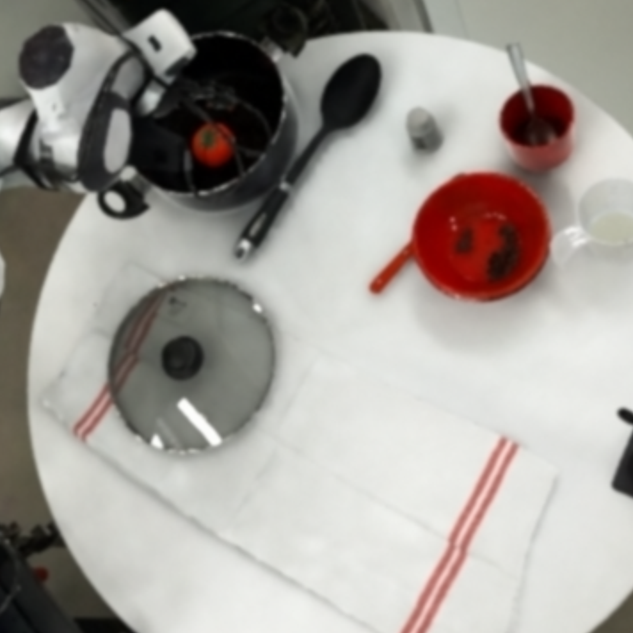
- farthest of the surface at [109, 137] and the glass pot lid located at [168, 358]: The glass pot lid located at [168, 358]
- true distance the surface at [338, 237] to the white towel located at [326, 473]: 0.3 m
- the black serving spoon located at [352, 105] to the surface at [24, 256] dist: 1.2 m
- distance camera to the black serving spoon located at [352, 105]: 1.4 m
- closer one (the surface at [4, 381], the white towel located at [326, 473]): The white towel located at [326, 473]
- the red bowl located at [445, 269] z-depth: 1.3 m
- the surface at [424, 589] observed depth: 1.2 m
